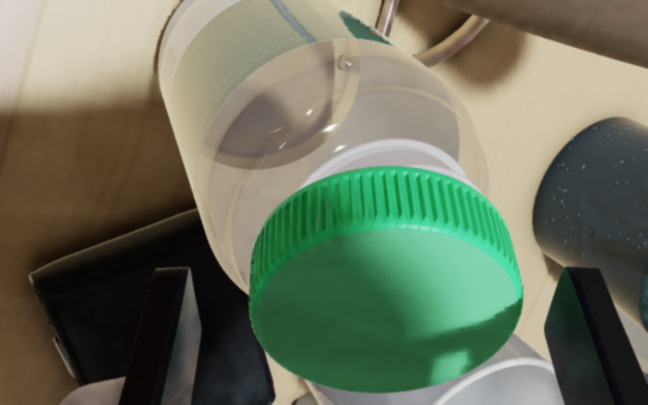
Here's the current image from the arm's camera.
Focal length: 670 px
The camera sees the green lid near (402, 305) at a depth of 5.6in.
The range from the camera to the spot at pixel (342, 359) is 6.1in.
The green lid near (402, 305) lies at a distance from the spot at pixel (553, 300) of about 1.3in.
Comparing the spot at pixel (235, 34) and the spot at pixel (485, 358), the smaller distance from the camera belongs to the spot at pixel (485, 358).
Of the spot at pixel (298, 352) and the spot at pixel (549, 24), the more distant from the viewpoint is the spot at pixel (549, 24).
